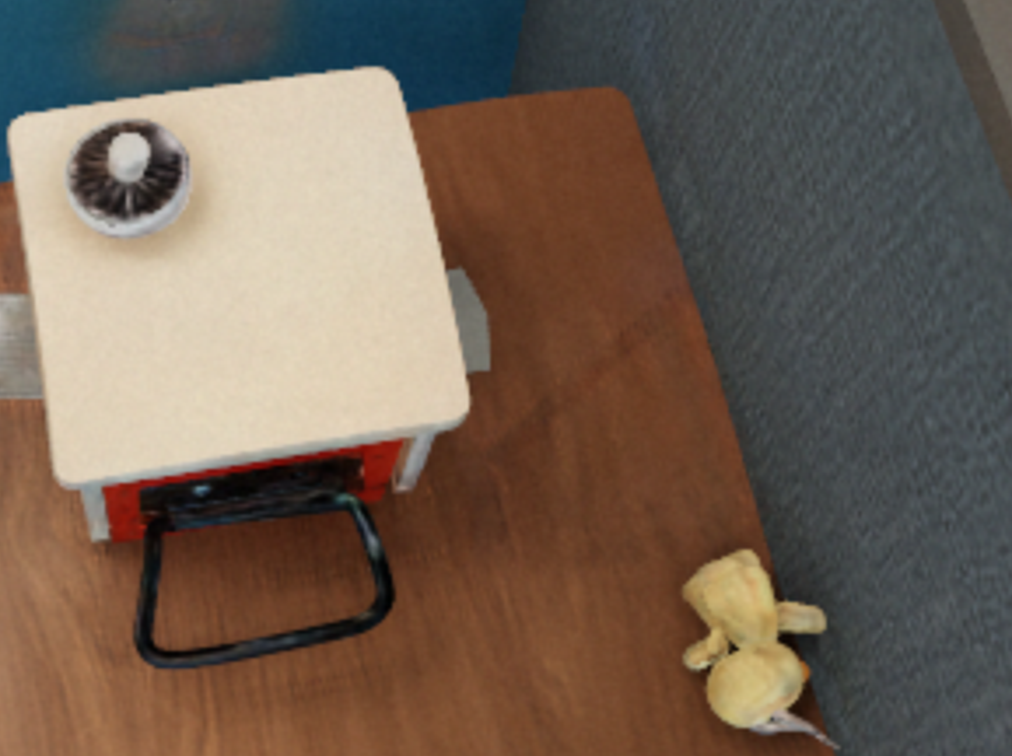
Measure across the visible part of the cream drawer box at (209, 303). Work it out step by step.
Real size: about 15.3 cm
Edge pixels: (35, 332), (444, 266)
Size in the image = sqrt((444 - 35)^2 + (332 - 266)^2) = 414 px
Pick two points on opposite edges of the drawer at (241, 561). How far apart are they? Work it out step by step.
Real size: about 9.4 cm
Edge pixels: (140, 578), (381, 540)
Size in the image = sqrt((381 - 140)^2 + (578 - 540)^2) = 244 px
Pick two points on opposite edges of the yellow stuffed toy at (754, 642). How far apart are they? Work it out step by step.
Real size: about 7.3 cm
Edge pixels: (745, 549), (764, 734)
Size in the image = sqrt((764 - 745)^2 + (734 - 549)^2) = 186 px
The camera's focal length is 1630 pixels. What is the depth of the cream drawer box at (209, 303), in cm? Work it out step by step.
Distance = focal length * real size / size in the image = 1630 * 15.3 / 414 = 60.2 cm
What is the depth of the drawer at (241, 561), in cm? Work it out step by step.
Distance = focal length * real size / size in the image = 1630 * 9.4 / 244 = 62.8 cm
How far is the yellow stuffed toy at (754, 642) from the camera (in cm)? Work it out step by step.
Distance = focal length * real size / size in the image = 1630 * 7.3 / 186 = 64.0 cm
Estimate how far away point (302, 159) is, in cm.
61.9
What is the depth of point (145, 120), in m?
0.601
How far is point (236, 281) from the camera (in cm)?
60.1
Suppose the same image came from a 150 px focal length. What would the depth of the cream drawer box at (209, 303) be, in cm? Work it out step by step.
Distance = focal length * real size / size in the image = 150 * 15.3 / 414 = 5.5 cm
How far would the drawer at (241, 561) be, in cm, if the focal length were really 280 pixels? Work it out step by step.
Distance = focal length * real size / size in the image = 280 * 9.4 / 244 = 10.8 cm
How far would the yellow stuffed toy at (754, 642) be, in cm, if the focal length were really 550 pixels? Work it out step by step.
Distance = focal length * real size / size in the image = 550 * 7.3 / 186 = 21.6 cm
